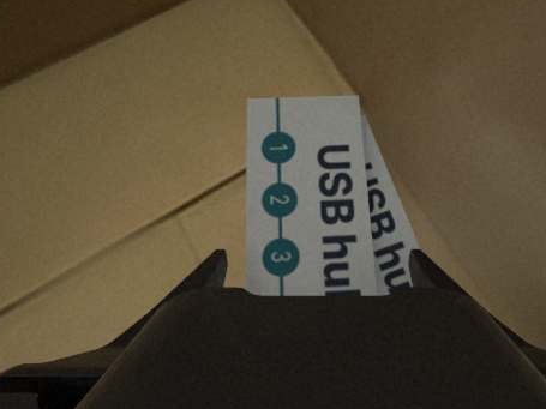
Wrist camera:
The usb hub box at x=312, y=136: still ahead of the fingertips after they advance 3 cm in the direction they face? (yes/no)

yes

Say how far the tool tip is from the surface at x=101, y=30.

24.8 cm

How far should I advance the hand so its fingertips are level with the surface at x=94, y=148?

10.2 cm

Quick one: lateral offset from the jaws to the usb hub box at x=312, y=136?

left 0.3 cm

Looking at the gripper, is the surface at x=94, y=148 off to its left or its right?

left

